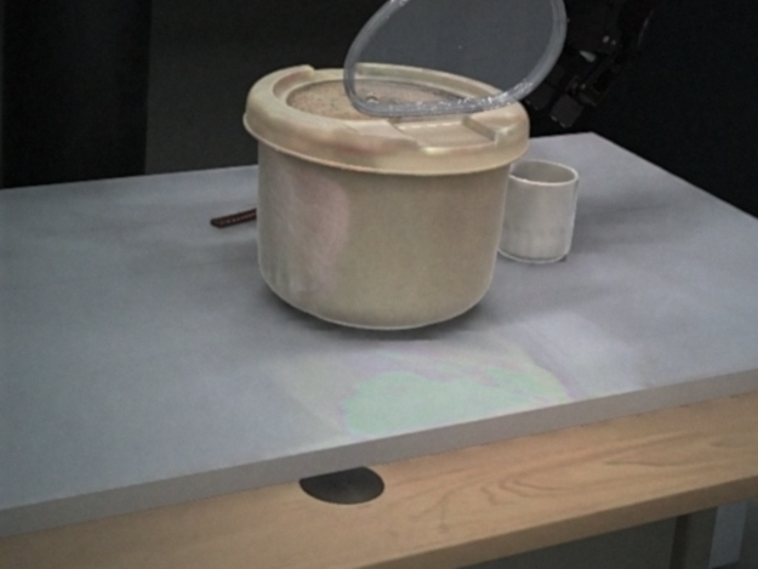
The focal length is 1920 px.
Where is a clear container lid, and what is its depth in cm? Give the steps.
Location: (466, 24)
Edge pixels: (319, 163), (563, 8)
Apparent size = √((563 − 319)² + (163 − 8)²) = 289 px
Actual size ≈ 19.4 cm
Depth = focal length × actual size / apparent size = 1920 × 19.4 / 289 = 128.9 cm
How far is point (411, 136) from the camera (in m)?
1.304
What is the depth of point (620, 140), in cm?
331.5
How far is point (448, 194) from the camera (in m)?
1.309
